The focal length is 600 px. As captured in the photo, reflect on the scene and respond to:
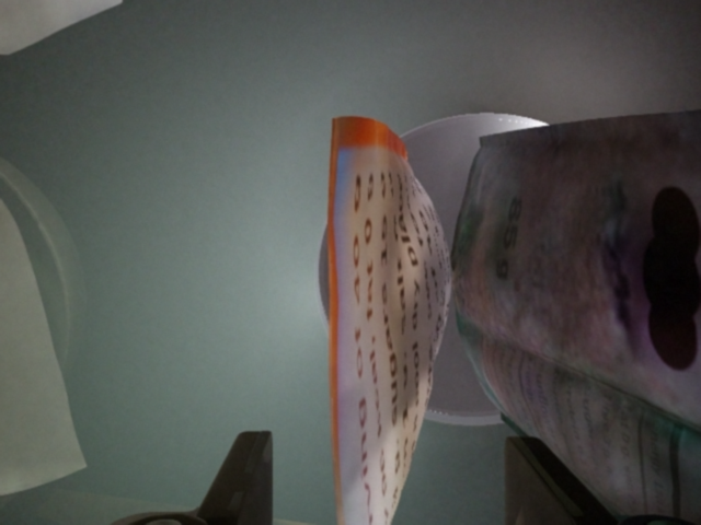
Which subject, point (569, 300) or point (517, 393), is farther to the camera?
point (517, 393)

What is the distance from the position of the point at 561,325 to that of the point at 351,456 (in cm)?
10.0

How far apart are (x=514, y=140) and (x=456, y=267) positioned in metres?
0.062

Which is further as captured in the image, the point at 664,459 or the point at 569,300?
the point at 569,300

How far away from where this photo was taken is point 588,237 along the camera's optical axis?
180mm

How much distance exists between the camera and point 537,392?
0.220 meters

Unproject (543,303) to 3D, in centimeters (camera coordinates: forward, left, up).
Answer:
(20.6, -6.6, -1.4)

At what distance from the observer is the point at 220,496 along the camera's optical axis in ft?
0.270

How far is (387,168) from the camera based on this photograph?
15.5cm

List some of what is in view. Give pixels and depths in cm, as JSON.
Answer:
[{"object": "pouch", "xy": [371, 210], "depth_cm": 13.9}]

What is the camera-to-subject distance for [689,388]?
15.1 cm

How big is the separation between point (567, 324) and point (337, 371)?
0.108 meters

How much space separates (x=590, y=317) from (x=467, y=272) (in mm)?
80

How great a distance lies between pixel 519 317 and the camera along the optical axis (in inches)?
8.65

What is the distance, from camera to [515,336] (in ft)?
0.739

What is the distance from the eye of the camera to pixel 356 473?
0.133m

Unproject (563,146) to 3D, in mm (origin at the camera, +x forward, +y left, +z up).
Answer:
(202, -71, 39)

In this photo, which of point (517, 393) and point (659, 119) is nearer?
point (659, 119)
